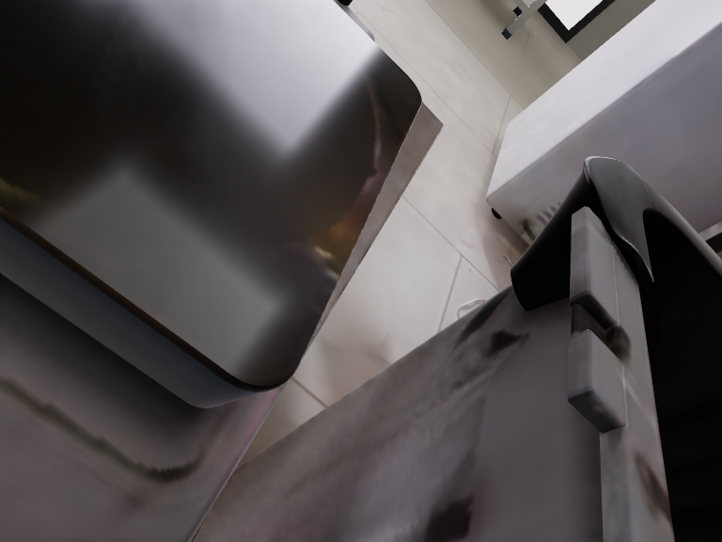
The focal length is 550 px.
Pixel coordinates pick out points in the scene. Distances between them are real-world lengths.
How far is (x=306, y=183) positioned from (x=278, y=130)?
0.034 meters

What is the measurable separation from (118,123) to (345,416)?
318mm

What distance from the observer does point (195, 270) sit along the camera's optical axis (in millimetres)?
206

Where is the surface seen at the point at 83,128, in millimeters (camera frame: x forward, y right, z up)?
(206, -105, 54)

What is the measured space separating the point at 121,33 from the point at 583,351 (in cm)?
23.6

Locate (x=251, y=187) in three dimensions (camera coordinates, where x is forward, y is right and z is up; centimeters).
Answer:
(24.9, -5.0, 3.8)

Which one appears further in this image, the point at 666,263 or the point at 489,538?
the point at 666,263

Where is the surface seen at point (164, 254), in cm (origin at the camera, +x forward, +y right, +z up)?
(20.1, -7.3, 0.6)

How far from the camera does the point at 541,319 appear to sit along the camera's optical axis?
0.308m

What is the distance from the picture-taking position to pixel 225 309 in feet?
0.676

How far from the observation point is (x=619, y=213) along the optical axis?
282 mm

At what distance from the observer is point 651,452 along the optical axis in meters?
0.180

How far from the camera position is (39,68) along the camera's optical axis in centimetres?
20.7

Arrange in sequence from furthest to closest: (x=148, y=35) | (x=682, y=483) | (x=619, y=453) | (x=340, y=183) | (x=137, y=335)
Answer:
(x=682, y=483) → (x=340, y=183) → (x=148, y=35) → (x=137, y=335) → (x=619, y=453)

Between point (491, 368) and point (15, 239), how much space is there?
24.4 centimetres

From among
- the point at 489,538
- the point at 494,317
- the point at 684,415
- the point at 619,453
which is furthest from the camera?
the point at 684,415

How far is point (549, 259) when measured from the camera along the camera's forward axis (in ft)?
1.011

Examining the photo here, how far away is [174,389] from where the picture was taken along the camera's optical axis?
0.221 m

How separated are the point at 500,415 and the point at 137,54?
24.4 cm

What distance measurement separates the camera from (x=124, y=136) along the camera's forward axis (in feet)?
0.711

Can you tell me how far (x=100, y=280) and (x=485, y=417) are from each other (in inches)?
7.85

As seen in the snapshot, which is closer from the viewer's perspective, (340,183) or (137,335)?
(137,335)

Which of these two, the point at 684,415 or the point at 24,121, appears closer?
the point at 24,121
